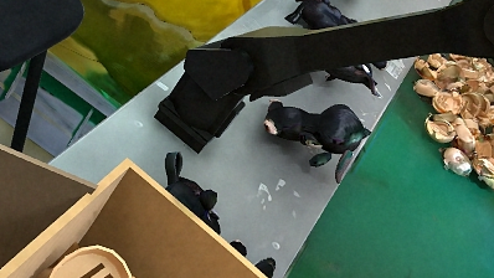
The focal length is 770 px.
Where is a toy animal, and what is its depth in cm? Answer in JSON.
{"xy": [344, 135], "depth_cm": 91.0}
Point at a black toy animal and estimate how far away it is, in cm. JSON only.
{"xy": [313, 14], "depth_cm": 112.4}
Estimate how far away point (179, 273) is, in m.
0.59
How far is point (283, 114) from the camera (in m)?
0.91
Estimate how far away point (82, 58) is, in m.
1.61
